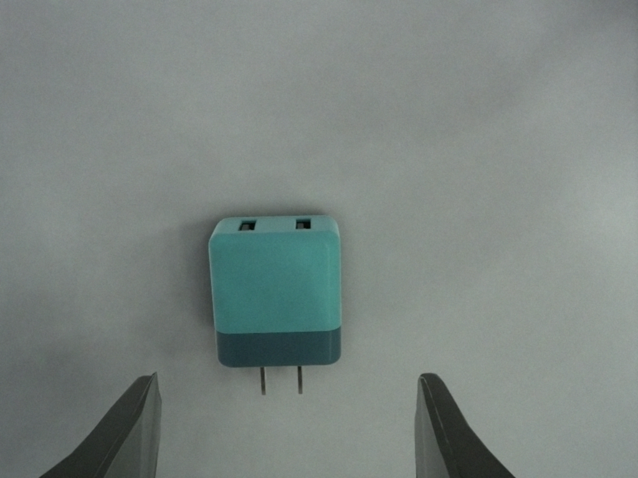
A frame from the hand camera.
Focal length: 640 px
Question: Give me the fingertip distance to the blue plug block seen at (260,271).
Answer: 5.7 cm

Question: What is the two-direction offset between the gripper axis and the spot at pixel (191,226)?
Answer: 3.4 cm to the left, then 3.2 cm up

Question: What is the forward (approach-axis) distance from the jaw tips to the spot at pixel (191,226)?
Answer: 7.6 cm

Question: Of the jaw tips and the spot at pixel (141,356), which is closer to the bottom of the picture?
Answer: the jaw tips

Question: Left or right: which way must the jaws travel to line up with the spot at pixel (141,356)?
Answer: left

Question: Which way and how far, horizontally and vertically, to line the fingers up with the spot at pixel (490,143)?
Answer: 6.7 cm to the right, then 6.0 cm up

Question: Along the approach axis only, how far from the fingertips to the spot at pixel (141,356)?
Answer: 7.6 cm

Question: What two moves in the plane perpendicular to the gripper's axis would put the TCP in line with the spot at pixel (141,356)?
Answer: 5.6 cm to the left, then 1.8 cm down

